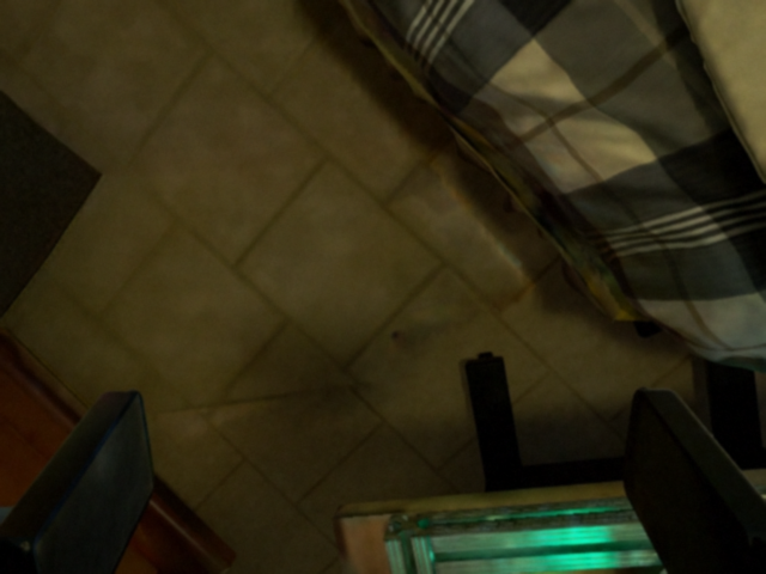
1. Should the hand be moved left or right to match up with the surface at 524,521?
Right
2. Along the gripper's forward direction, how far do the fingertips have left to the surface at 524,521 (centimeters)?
28.9 centimeters
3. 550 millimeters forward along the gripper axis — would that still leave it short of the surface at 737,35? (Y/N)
N
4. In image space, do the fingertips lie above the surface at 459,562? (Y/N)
Y
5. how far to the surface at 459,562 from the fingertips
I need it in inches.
16.9 inches
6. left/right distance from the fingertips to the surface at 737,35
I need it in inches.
Right: 9.0 inches
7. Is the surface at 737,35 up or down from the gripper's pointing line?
Up
